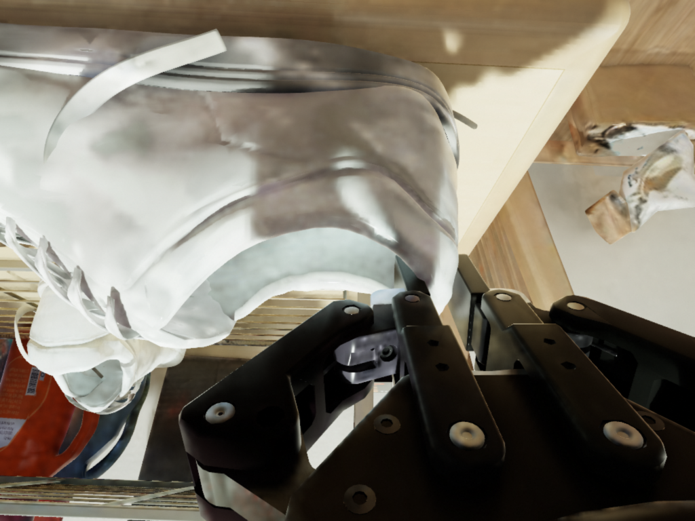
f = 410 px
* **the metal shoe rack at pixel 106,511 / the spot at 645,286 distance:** 51.4 inches
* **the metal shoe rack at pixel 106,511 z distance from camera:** 12.0 inches
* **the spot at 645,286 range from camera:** 45.0 inches
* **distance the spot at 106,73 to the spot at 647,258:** 55.1 inches
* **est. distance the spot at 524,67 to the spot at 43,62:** 8.1 inches
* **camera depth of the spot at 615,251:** 46.7 inches
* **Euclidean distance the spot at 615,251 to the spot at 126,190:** 53.0 inches
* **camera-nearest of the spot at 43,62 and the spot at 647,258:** the spot at 43,62
